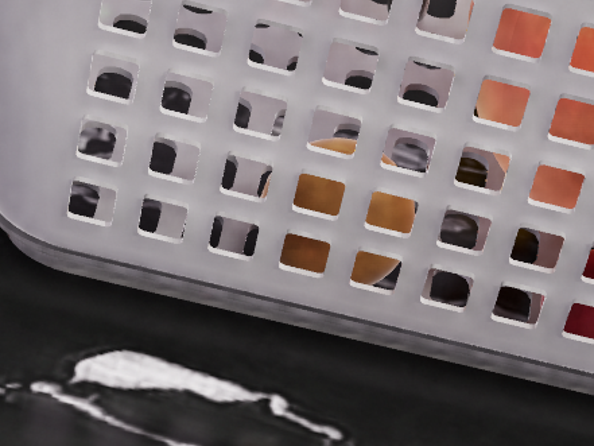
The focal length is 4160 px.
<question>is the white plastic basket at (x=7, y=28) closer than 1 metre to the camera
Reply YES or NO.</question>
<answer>YES</answer>
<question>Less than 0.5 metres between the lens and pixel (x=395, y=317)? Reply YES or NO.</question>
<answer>NO</answer>
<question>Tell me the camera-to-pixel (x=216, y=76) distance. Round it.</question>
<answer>0.57 metres</answer>
